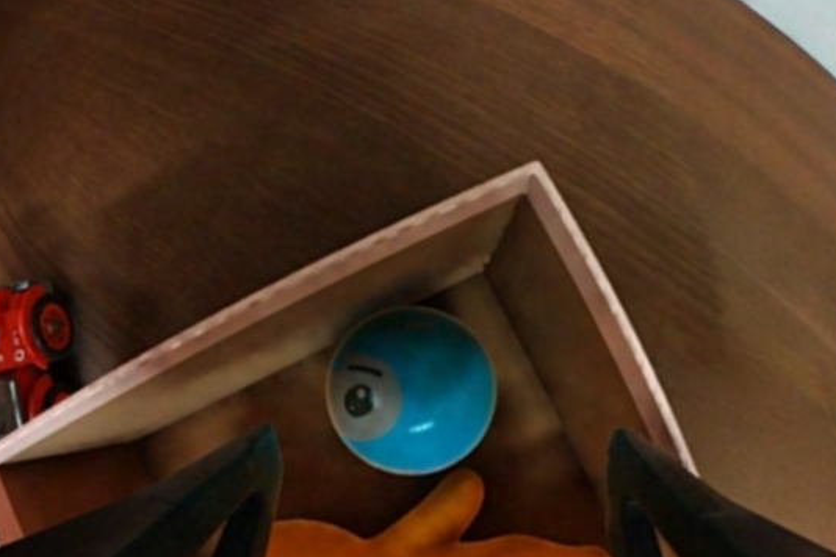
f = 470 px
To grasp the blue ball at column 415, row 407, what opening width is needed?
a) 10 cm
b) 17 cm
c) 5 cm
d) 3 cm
c)
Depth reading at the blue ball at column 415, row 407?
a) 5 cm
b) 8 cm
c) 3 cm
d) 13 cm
d)
